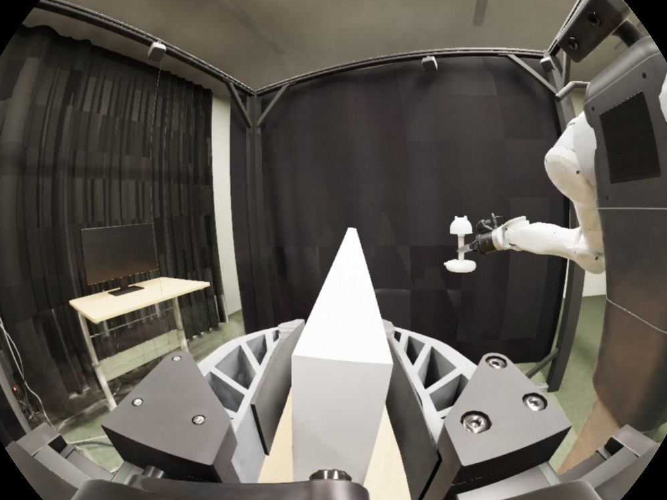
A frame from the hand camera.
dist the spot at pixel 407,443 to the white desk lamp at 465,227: 0.957 m
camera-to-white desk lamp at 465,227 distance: 0.881 m
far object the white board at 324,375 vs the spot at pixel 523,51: The spot at pixel 523,51
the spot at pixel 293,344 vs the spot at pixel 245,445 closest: The spot at pixel 245,445
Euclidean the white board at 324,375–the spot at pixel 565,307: 1.711 m
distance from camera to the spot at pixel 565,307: 1.080 m
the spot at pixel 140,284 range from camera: 1.482 m
